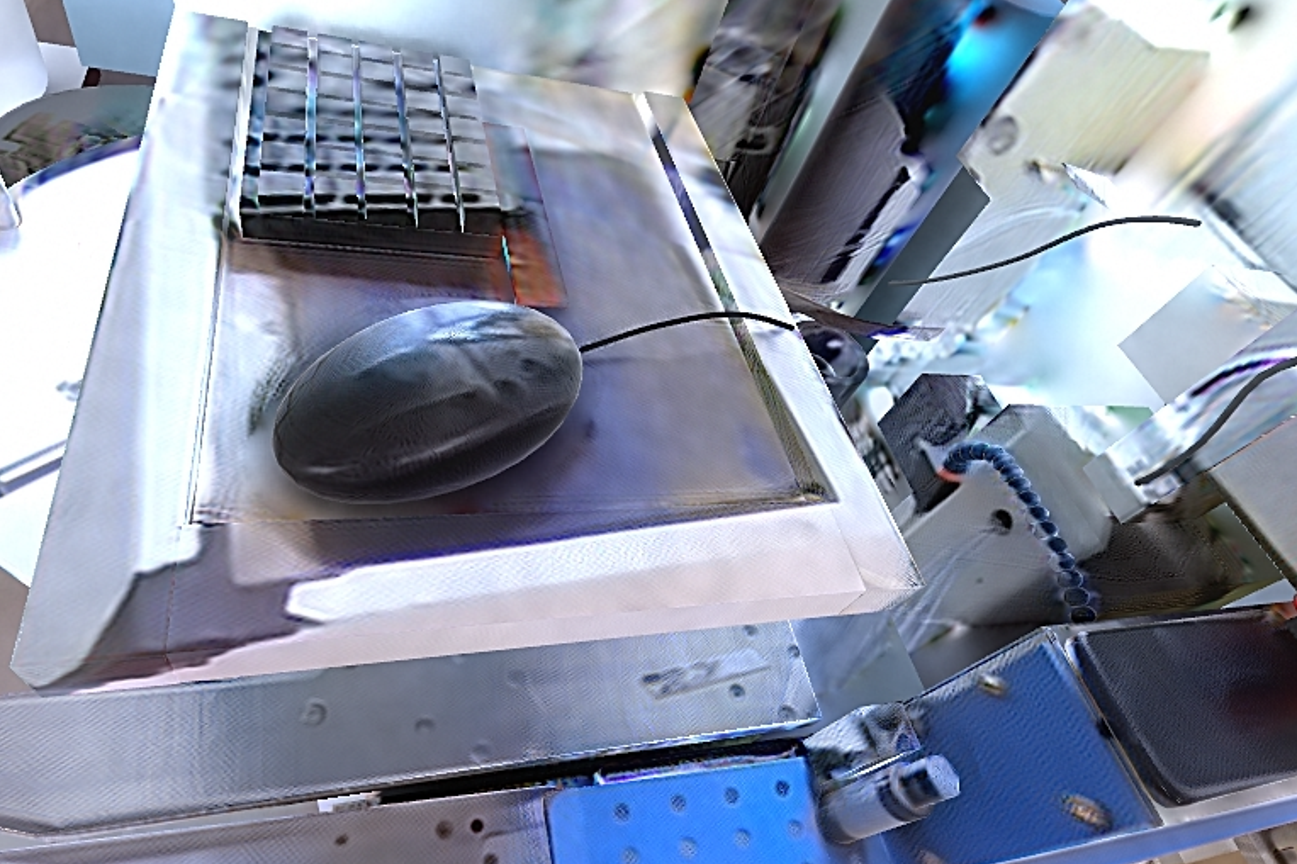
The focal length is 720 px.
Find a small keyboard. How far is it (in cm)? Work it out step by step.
Pixel: (326, 168)
Opposite edges: (248, 131), (488, 151)
Apparent size = √((488 − 248)² + (151 − 131)²) = 241 px
Real size ≈ 9.6 cm
Distance from the camera = focal length × real size ÷ apparent size = 720 × 9.6 ÷ 241 = 28.7 cm
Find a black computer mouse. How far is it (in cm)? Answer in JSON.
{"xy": [409, 408], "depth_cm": 20.7}
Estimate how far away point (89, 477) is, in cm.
19.2
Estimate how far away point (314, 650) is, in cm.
18.9
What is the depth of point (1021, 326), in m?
0.908
